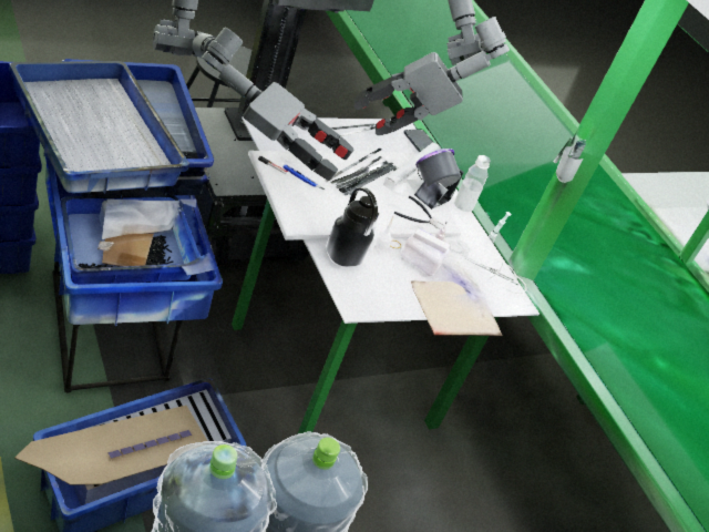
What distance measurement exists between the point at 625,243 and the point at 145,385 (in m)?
1.61

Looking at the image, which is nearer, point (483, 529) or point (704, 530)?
point (704, 530)

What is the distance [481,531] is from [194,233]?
1.31 m

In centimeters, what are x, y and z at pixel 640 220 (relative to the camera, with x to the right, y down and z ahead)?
(96.0, -15.4, 309.0)

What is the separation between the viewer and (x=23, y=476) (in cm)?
260.8

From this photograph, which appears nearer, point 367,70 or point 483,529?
point 483,529

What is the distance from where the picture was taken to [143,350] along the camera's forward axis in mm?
3063

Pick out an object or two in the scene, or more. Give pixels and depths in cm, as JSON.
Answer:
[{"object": "white slab", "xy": [304, 203], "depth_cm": 260.8}, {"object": "cardboard", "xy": [119, 446], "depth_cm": 259.5}, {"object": "large blue crate", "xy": [102, 307], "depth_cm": 262.7}, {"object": "striped sheet", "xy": [203, 418], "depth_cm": 277.3}]

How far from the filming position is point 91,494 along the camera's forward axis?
2520mm

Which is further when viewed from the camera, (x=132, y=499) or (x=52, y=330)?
(x=52, y=330)

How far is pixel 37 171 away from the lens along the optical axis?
113.38 inches

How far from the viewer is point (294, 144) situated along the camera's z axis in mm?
2525

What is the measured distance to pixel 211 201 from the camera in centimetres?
314.7

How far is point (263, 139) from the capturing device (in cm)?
281.4

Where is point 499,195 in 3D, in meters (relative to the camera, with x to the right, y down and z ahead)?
(0.463, -0.225, 2.954)

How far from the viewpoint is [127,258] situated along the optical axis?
2.77m

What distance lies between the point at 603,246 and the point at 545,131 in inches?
24.60

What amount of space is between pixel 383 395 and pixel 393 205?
0.80 meters
